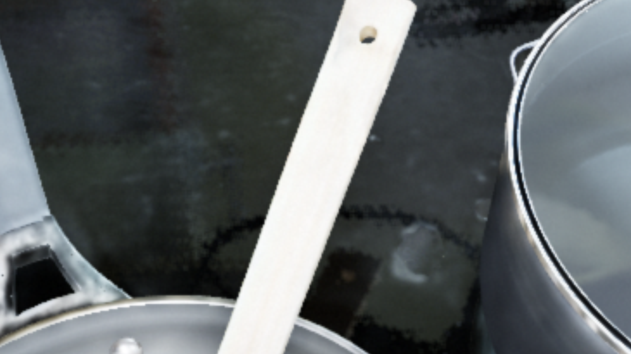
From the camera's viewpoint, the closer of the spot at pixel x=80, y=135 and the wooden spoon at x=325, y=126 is the wooden spoon at x=325, y=126.
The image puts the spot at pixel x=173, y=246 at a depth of 0.488 meters.
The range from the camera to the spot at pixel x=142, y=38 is 0.557 meters.
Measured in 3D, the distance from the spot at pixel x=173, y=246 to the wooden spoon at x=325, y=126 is 0.101 meters.
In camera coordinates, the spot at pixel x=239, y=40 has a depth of 0.559 meters.
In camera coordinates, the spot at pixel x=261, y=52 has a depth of 0.554 meters.
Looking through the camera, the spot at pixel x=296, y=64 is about 0.550 meters away.
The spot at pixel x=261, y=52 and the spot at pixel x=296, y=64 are 0.018 meters apart.
